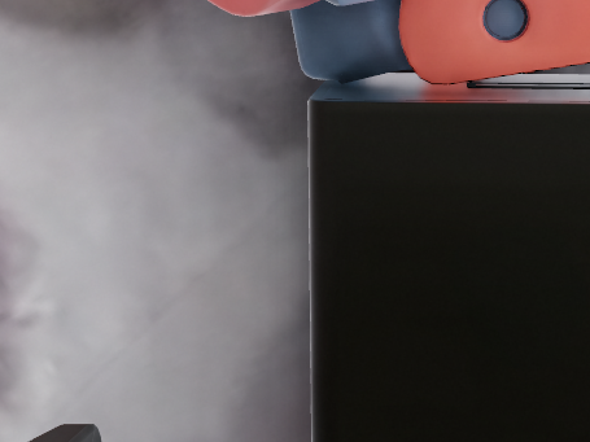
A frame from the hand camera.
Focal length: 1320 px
Query: How much distance separates the camera from the black plug charger at [545, 434]?
a) 65 mm
b) 116 mm
Result: b
Query: Point [59, 44] and point [366, 271]: which of them is farther from the lens?
a) point [366, 271]
b) point [59, 44]
Result: b
Query: How far does the camera sit from point [464, 414]?
a) 633 mm
b) 360 mm
c) 116 mm
d) 204 mm
Result: c
Query: how far is it point [282, 437] to the black plug charger at [545, 434]
a) 41 mm
b) 65 mm
c) 102 mm
Result: a
Query: How far does point [14, 84] sit from point [59, 44]? Answer in mm.
Result: 7 mm
Query: What's the distance to point [226, 196] from the camera position?
a) 145 mm
b) 210 mm
Result: a
Query: Estimate the true distance between point [366, 271] and point [226, 196].
a) 53 mm
b) 82 mm
c) 22 mm
d) 34 mm
Result: d
